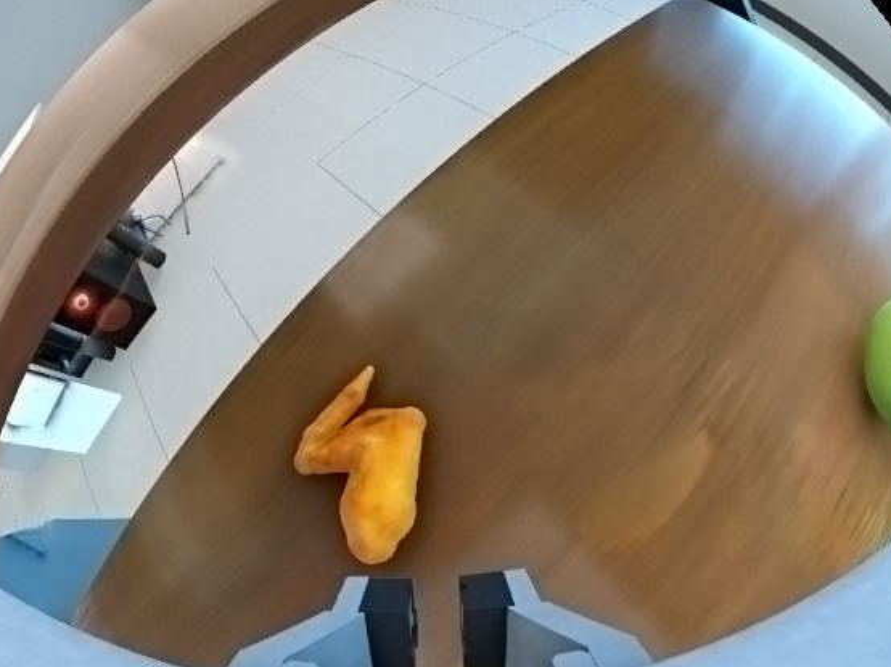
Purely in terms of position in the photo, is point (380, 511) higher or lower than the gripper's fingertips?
higher
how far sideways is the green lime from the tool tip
189 millimetres right
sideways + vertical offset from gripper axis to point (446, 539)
4 millimetres right and 11 millimetres down
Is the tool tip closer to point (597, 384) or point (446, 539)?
point (446, 539)
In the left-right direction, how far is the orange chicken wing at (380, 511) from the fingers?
19 millimetres left
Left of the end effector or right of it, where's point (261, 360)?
left
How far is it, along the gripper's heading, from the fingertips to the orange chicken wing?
44 millimetres
